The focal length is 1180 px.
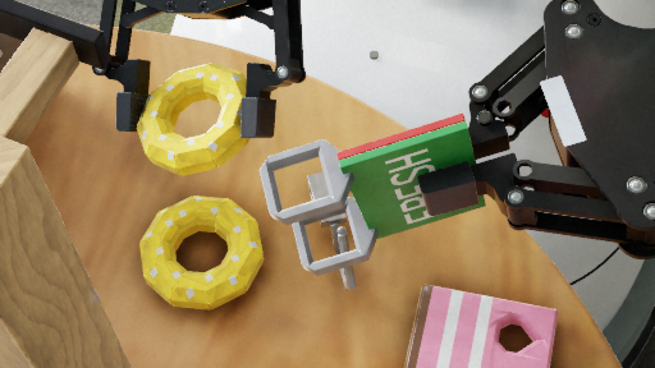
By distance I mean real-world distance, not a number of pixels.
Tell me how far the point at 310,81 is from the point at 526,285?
15.2 centimetres

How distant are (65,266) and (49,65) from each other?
51 mm

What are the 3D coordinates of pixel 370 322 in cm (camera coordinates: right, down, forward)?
(1.9, 6.1, 52.0)

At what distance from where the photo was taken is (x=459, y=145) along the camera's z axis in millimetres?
376

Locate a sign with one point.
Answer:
(392, 207)

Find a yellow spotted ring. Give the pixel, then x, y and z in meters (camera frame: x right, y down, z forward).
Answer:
(179, 153), at (-0.064, -0.013, 0.508)

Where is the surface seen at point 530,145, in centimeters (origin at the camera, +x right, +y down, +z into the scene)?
(16.9, -3.2, 98.1)

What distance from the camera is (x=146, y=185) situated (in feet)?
1.845

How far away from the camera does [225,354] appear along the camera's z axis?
1.690 ft

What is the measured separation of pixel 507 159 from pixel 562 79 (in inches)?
1.25

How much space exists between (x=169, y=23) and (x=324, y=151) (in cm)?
126.3

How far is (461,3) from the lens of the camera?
3.300 ft

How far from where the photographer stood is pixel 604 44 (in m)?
0.391

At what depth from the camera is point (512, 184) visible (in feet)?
1.268

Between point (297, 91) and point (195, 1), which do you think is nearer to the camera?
point (195, 1)

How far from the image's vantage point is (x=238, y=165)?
0.566 m

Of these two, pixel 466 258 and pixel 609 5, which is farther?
pixel 609 5

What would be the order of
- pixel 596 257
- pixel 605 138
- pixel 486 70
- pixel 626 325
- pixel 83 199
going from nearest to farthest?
pixel 605 138 < pixel 83 199 < pixel 486 70 < pixel 596 257 < pixel 626 325

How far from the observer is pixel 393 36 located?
995mm
